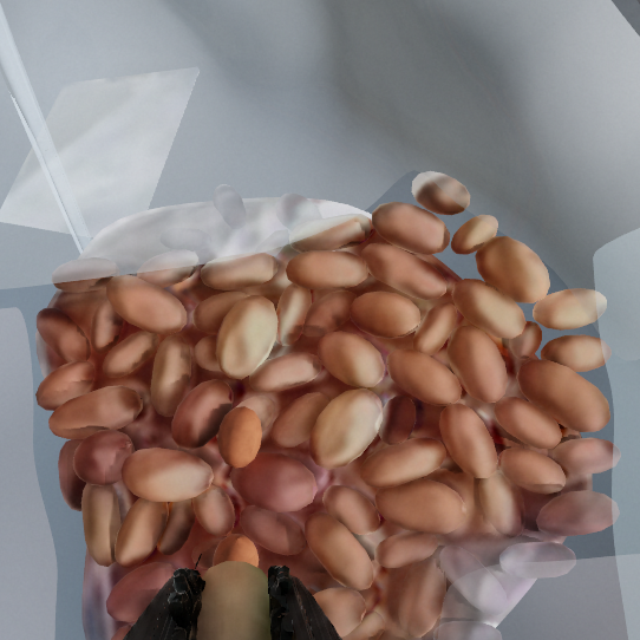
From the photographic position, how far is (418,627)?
125mm

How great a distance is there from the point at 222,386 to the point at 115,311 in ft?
0.100

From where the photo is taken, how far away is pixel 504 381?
0.453ft

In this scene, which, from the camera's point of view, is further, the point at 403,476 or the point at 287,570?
the point at 403,476

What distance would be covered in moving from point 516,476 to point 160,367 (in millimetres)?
80

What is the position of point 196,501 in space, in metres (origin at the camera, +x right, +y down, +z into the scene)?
(-0.026, 0.039, 0.126)

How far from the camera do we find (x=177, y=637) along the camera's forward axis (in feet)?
0.221

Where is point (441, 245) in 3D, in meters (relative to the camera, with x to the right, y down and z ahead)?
(0.025, -0.015, 0.145)

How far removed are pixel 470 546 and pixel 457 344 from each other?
0.043m

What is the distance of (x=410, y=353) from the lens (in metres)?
0.135

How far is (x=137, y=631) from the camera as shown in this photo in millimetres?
67

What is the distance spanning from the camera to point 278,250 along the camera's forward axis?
149 millimetres

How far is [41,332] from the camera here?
141 millimetres

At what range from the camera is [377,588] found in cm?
12.9

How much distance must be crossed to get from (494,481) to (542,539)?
16mm

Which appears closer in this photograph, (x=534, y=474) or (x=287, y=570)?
(x=287, y=570)

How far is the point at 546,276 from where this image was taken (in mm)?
140

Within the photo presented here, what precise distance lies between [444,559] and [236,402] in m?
0.056

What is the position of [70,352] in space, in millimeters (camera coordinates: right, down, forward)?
(-58, 7, 138)

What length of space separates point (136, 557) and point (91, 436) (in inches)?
1.08
